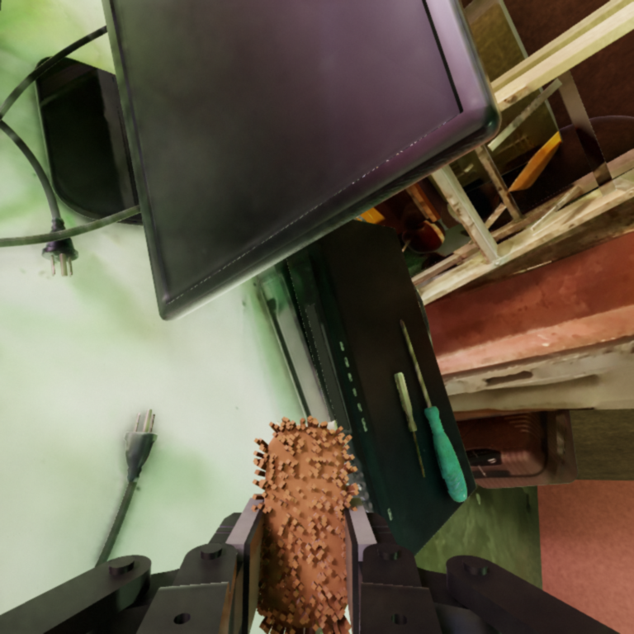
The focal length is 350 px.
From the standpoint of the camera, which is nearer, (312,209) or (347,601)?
(347,601)

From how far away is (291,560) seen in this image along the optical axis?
106 millimetres

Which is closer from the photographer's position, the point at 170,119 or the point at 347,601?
the point at 347,601

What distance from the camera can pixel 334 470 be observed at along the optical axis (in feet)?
0.385

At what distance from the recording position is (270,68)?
0.204 meters

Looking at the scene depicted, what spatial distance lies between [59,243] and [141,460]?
0.200 meters

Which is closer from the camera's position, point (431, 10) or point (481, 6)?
point (431, 10)

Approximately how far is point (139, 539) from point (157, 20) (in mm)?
425

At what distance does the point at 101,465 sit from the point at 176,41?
341 mm

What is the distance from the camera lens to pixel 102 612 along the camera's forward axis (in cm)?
6.8

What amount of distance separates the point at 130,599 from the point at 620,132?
129.9 cm

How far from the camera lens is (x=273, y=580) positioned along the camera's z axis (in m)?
0.105

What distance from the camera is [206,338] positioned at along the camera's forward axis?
40.3 centimetres

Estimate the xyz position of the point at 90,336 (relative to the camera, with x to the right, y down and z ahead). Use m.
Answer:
(-0.206, 0.018, 0.322)

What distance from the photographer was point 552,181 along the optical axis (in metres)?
1.004

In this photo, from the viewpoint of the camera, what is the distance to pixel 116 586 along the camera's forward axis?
0.072m

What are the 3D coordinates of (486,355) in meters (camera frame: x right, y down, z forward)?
(0.574, 0.130, 1.197)
